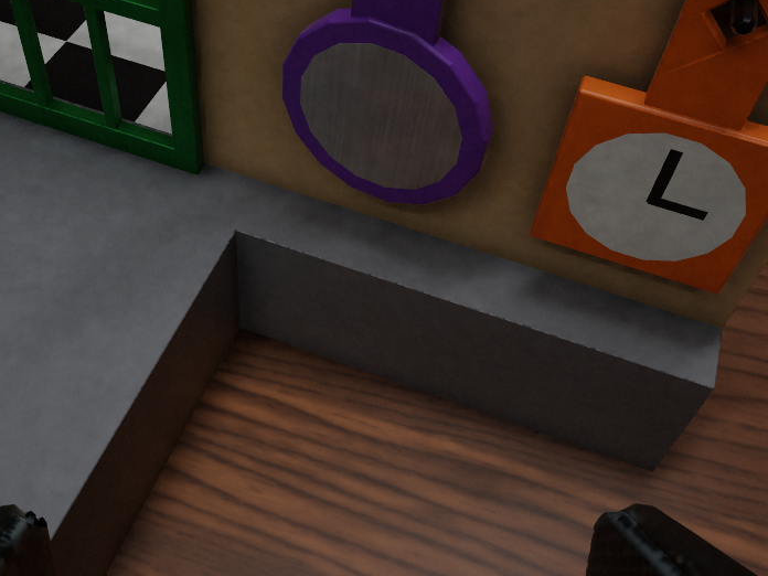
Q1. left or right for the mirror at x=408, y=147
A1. right

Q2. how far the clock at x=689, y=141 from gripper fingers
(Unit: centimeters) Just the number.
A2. 15.0

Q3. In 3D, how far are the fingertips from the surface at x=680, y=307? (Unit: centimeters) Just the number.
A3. 19.8

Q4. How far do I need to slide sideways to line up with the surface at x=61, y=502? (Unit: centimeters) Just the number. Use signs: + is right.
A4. -6.5

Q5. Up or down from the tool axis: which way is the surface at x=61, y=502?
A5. down

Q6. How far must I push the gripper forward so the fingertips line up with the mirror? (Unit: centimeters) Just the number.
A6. 15.3

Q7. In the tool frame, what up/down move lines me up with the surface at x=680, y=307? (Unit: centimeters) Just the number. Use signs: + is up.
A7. -6.1

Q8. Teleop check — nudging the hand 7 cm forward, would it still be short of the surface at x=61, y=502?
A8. yep

